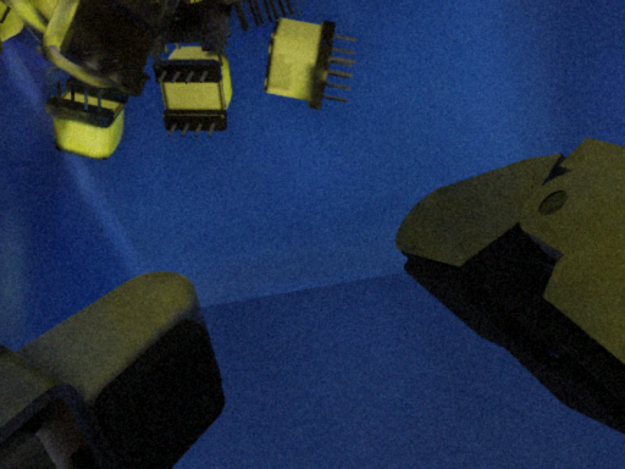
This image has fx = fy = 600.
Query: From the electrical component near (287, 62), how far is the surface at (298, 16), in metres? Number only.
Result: 0.019
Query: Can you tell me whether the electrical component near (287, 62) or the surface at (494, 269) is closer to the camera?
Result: surface at (494, 269)
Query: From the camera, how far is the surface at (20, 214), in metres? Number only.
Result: 0.165
